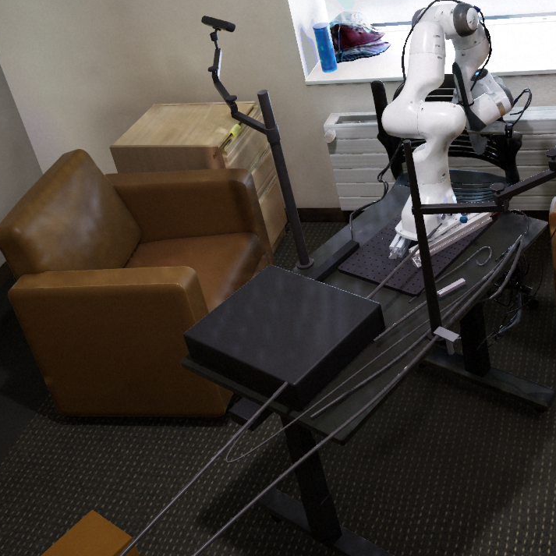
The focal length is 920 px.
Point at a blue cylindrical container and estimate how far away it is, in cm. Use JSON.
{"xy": [327, 53], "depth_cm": 409.8}
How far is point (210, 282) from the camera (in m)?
3.44
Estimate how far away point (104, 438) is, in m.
3.43
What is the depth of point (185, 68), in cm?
424.3
